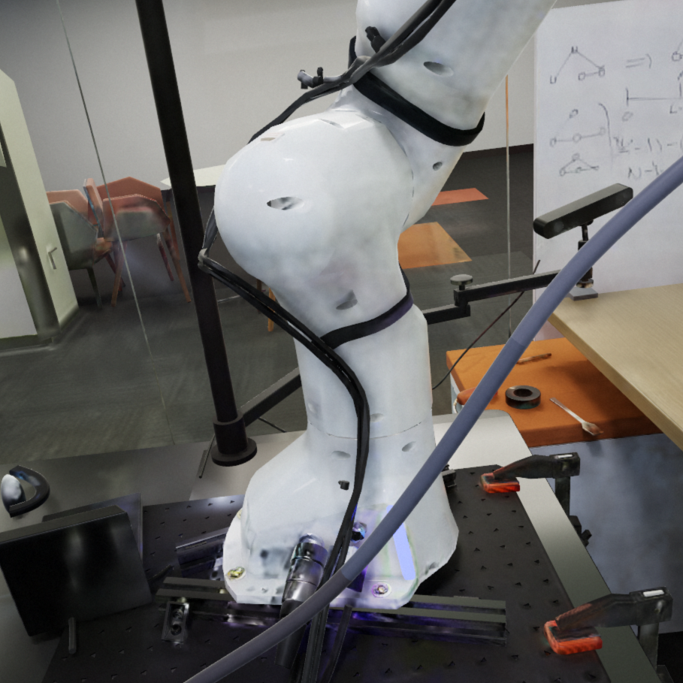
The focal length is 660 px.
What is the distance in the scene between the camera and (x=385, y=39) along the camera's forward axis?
0.41m

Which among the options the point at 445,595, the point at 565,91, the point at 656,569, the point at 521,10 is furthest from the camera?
the point at 656,569

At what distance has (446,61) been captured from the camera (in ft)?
1.30

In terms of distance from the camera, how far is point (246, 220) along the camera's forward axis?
15.89 inches

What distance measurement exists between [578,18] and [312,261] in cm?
105.3

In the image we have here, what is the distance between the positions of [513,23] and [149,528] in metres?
0.61

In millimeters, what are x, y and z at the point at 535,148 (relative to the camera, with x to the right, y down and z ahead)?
(375, -374, 1286)

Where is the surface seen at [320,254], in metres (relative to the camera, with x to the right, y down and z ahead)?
(-0.013, -0.054, 0.407)

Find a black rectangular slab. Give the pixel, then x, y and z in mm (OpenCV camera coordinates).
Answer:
[37, 567], at (-268, 200, 577)

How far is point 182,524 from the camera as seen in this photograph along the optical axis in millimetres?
732

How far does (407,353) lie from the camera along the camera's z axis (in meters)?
0.51

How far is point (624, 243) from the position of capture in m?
1.36

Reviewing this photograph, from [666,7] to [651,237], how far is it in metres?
0.42

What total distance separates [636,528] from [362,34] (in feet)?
3.81

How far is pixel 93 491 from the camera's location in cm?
83.7

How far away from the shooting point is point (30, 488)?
859 millimetres

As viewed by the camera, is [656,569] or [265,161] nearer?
[265,161]

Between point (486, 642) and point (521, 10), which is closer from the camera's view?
point (521, 10)
